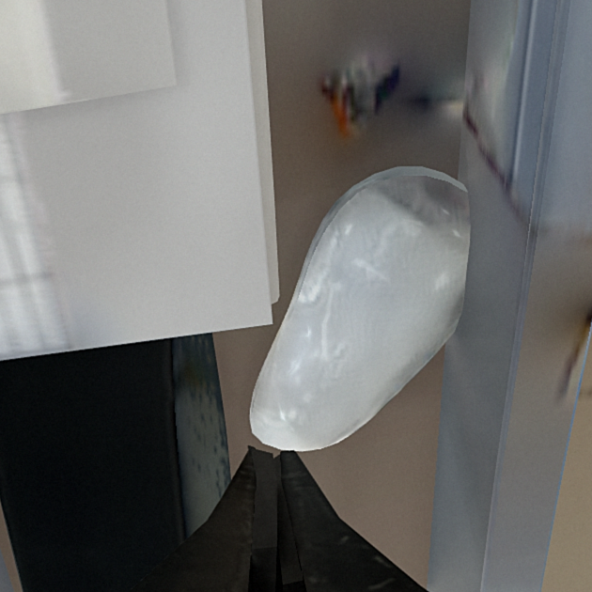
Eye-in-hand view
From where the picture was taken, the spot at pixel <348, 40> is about 123 mm away.
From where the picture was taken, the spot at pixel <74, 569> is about 153 mm away.
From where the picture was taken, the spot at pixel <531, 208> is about 99 mm away.
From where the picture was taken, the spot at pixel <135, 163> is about 93 mm away.
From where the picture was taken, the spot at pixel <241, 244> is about 100 mm away.
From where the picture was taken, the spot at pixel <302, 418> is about 149 mm away.
